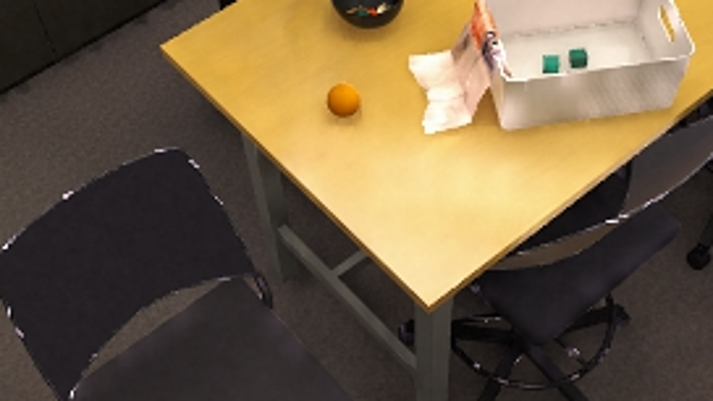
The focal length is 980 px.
For this image, determine the depth of the white plastic bin near column 625, row 32. Answer: 2.18 m
Verify: the point at column 182, row 64 has smaller depth from the camera than the point at column 436, row 245. Write 1 for yes and 0 for no. Answer: 0
Say the depth of the pink cloth near column 457, row 93. Answer: 2.10 m
From this vantage point, how far off is the point at column 250, row 24? Answer: 2.27 m
Taking depth into account, what's the distance between the white plastic bin near column 625, row 32 and the pink cloth near column 457, row 93? Answer: 0.41 m
